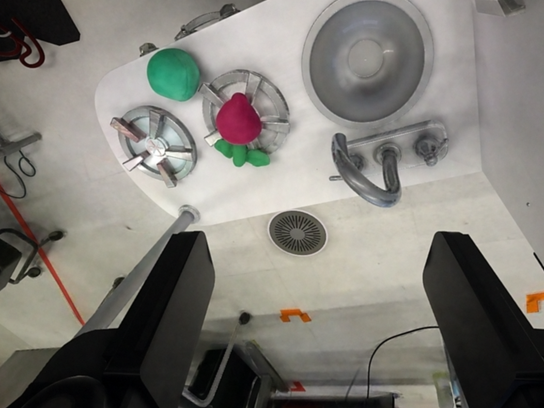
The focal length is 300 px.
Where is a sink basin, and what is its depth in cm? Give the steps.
Pixel: (383, 31)
Opposite edges: (309, 30), (425, 87)
Apparent size = √((425 - 309)² + (87 - 30)²) = 129 px
Actual size ≈ 16.3 cm
Depth = focal length · actual size / apparent size = 300 · 16.3 / 129 = 37.9 cm
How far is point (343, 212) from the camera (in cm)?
105.3
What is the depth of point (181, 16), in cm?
78.7
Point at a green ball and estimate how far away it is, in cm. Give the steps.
Pixel: (176, 64)
Opposite edges: (165, 97), (181, 49)
Apparent size = √((181 - 165)² + (97 - 49)²) = 51 px
Actual size ≈ 6.5 cm
Depth = focal length · actual size / apparent size = 300 · 6.5 / 51 = 38.2 cm
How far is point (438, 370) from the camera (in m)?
1.499
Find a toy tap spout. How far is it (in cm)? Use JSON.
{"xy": [392, 184], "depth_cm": 34.0}
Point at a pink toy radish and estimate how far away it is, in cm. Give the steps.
Pixel: (237, 129)
Opposite edges: (221, 136), (261, 126)
Apparent size = √((261 - 221)² + (136 - 126)²) = 41 px
Actual size ≈ 5.7 cm
Depth = focal length · actual size / apparent size = 300 · 5.7 / 41 = 41.7 cm
